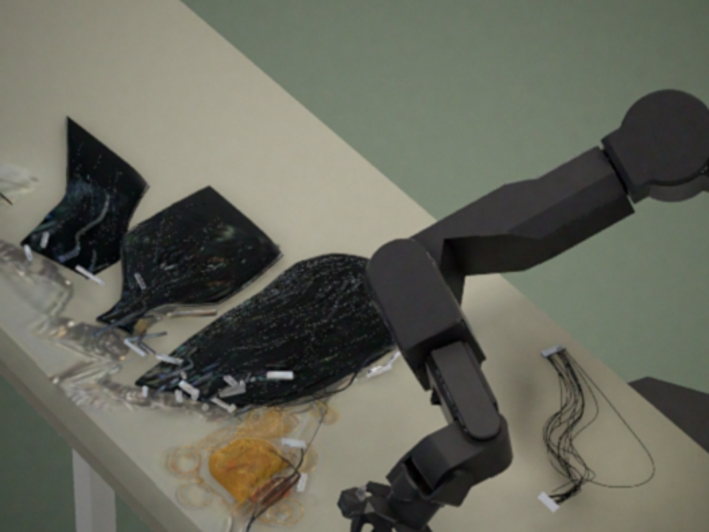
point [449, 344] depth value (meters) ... 3.30
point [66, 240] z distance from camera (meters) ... 3.72
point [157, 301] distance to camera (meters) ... 3.64
